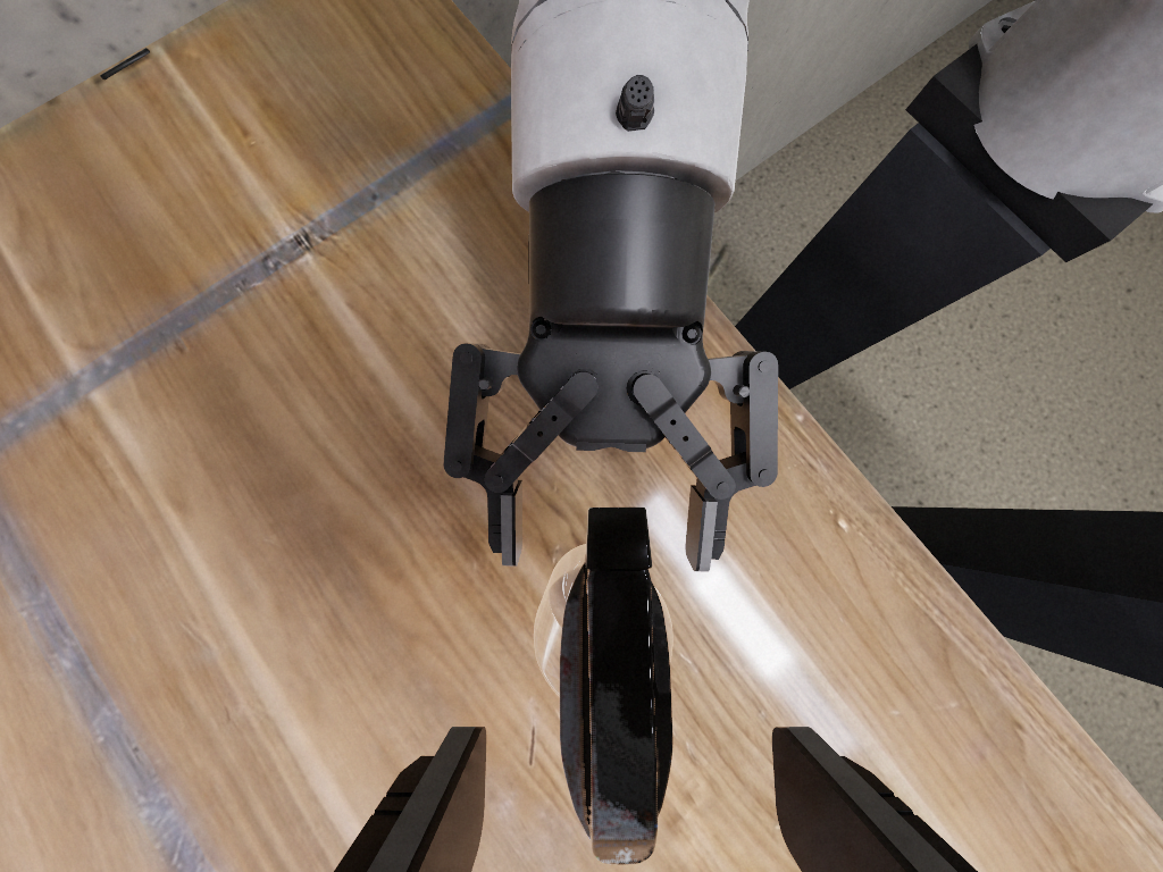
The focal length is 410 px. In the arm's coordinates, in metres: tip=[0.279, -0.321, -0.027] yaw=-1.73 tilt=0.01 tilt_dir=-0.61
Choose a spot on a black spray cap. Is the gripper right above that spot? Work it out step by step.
Black spray cap: at (630, 793)
Where the gripper would land: (628, 765)
Error right in the picture ≈ 0.001 m
Error up in the picture ≈ -0.006 m
Picture right, in the arm's axes = (cos(yaw), sin(yaw)) = (cos(-1.73), sin(-1.73)) = (-0.159, -0.987)
Picture up, in the arm's axes = (-sin(yaw), cos(yaw)) = (0.987, -0.159)
Move = error right × picture right + error up × picture up = 0.001 × (-0.159, -0.987) + (-0.006) × (0.987, -0.159) = (-0.006, 0.000) m
Target = tip + move = (0.279, -0.321) + (-0.006, 0.000) = (0.273, -0.321) m
Distance to move = √((-0.006)² + 0.000²) = 0.006 m
Lined up (within 0.02 m)? 0.006 < 0.02, so yes
